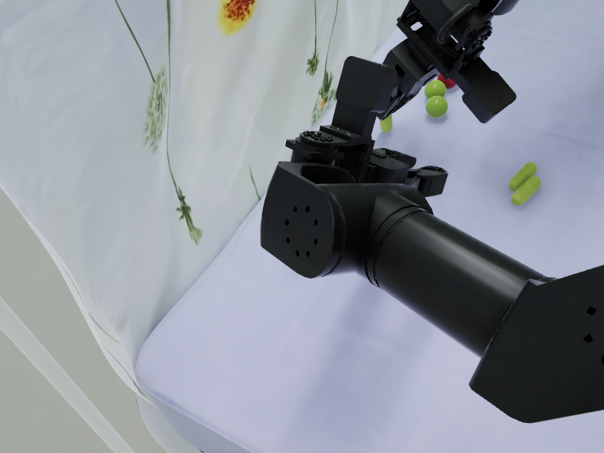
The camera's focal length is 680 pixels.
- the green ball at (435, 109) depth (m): 1.051
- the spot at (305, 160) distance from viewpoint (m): 0.629
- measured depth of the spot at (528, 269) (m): 0.478
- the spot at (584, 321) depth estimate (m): 0.379
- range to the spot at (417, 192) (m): 0.604
